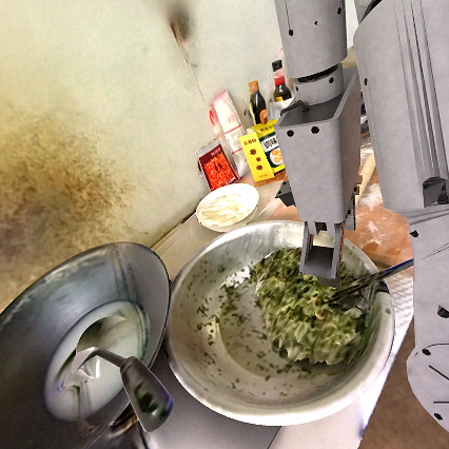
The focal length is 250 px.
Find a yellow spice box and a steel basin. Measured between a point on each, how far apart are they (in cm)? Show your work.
Yellow spice box: at (253, 159), depth ≈ 74.7 cm
Steel basin: at (208, 345), depth ≈ 42.8 cm
Difference across the image ≈ 42.9 cm
Depth difference = 74.7 - 42.8 = 31.9 cm
Total distance = √(difference across the image² + depth difference²) = √(42.9² + 31.9²) = 53.5 cm
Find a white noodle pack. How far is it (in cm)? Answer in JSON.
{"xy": [219, 103], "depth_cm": 71.6}
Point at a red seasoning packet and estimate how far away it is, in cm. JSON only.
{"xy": [219, 177], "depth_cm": 78.3}
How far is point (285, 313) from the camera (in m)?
0.422
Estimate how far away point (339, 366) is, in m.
0.342
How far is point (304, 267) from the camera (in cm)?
23.9
